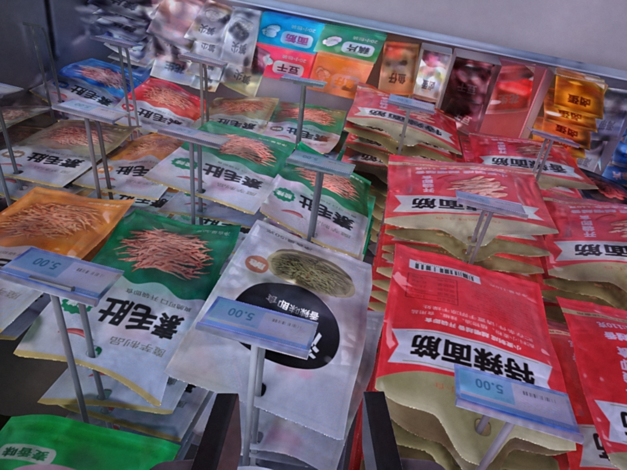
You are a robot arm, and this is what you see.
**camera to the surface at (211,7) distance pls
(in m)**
Roughly 1.202m from the viewpoint.

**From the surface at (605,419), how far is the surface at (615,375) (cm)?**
Just about 6.0cm.

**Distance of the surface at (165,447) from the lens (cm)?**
Around 41.2cm.

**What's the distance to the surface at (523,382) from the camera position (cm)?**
About 36.7cm.

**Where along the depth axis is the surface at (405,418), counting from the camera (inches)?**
I'd say 17.0in.

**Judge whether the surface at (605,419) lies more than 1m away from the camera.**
no

